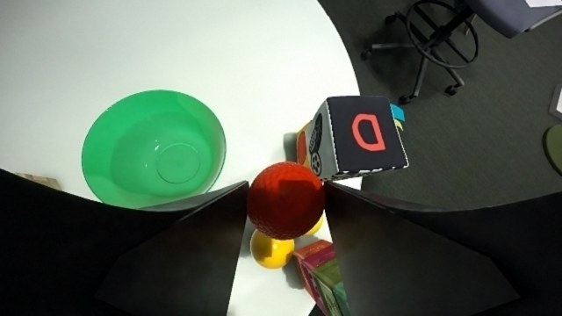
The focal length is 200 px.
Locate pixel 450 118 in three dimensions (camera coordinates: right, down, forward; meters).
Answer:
(1.170, -0.277, 1.413)

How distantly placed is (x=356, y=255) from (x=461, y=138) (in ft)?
5.87

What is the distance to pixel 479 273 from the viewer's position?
0.03 m

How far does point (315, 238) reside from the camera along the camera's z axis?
326 millimetres

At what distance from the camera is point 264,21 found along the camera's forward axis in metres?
0.41

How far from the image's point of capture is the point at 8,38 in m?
0.32

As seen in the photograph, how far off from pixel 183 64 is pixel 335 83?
28.6 cm

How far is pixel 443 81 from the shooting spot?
1488 mm

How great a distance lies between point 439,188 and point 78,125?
161.1 cm

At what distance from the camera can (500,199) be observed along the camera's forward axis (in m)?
1.32

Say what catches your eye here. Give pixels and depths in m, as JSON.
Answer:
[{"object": "red toy strawberry", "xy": [290, 199], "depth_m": 0.091}, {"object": "chair", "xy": [507, 17], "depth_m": 0.852}]

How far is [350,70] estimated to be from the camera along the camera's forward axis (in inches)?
16.67

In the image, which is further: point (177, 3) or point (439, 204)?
point (439, 204)

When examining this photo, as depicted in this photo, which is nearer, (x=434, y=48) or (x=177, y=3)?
(x=177, y=3)

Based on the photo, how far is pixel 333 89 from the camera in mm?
404

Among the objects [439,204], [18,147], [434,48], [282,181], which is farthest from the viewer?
[434,48]

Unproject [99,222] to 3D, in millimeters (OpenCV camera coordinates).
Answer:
(-22, 8, 25)

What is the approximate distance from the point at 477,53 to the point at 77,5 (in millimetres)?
1786
